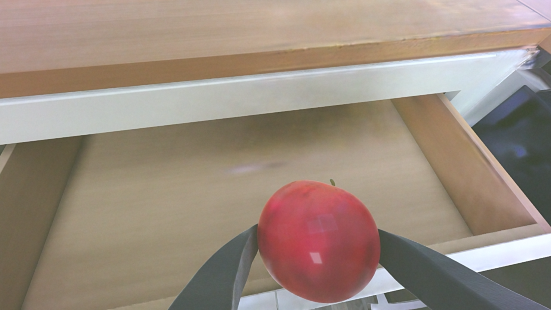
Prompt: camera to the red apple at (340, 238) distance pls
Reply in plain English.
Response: The red apple at (340, 238) sits about 10.5 cm away.

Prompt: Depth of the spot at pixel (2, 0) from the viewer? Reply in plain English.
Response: The depth is 26.6 cm.

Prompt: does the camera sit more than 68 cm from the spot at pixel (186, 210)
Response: Nope.

